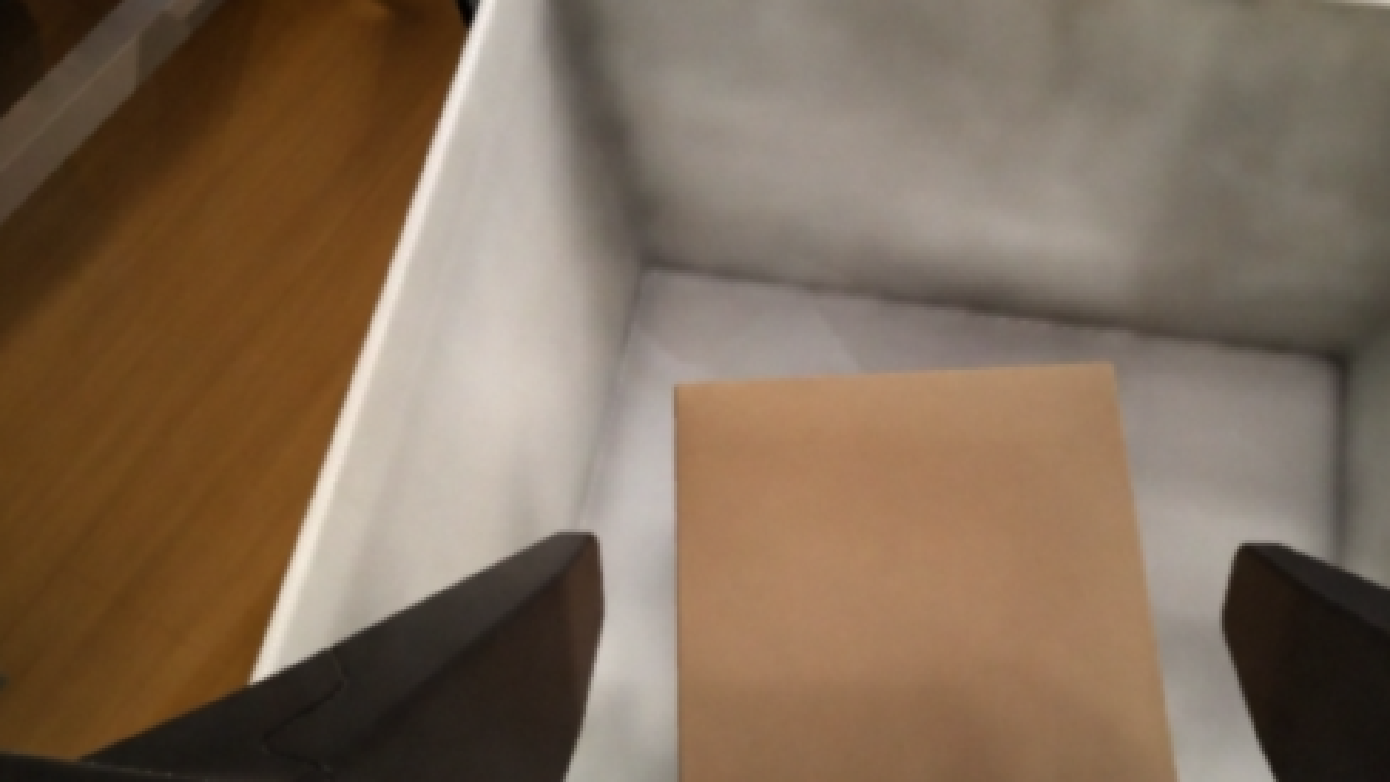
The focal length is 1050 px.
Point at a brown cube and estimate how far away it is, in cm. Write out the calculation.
Position in the image: (871, 547)
Edge pixels: (676, 618), (1148, 594)
Span in the image = sqrt((1148 - 676)^2 + (618 - 594)^2) = 473 px
Real span: about 5.8 cm
Distance = focal length * real span / span in the image = 1050 * 5.8 / 473 = 12.9 cm
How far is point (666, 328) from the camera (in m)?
0.206
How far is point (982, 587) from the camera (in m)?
0.131
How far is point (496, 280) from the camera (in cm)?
14.0
